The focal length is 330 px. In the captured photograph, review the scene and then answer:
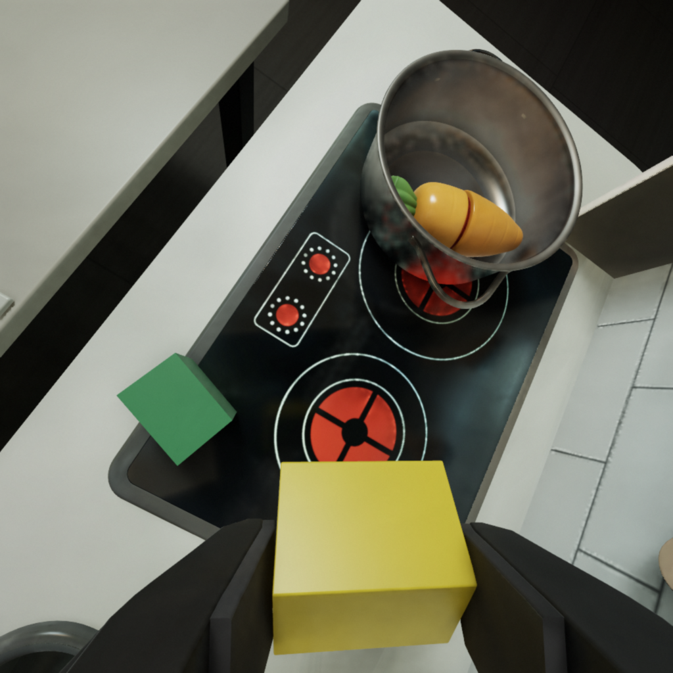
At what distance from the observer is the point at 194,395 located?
0.14m

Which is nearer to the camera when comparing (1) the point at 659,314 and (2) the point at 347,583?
(2) the point at 347,583

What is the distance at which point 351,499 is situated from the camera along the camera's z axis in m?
0.07

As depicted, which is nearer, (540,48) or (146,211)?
(146,211)

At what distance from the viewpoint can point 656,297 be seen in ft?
0.72

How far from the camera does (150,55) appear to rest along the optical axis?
0.32 meters

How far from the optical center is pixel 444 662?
0.19 metres

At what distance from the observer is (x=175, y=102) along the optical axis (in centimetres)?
31.9

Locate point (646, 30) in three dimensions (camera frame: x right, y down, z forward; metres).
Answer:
(1.117, -1.103, 1.202)

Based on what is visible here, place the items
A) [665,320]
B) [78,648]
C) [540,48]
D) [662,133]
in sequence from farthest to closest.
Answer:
[662,133]
[540,48]
[665,320]
[78,648]

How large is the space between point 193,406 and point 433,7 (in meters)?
0.33

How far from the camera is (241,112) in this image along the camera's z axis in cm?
46.4

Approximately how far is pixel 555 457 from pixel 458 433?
0.235 feet

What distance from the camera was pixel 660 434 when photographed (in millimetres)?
174

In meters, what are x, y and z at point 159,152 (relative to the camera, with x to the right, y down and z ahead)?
(-0.166, -0.173, 0.312)

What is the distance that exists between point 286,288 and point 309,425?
7.9cm

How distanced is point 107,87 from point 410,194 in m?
0.32
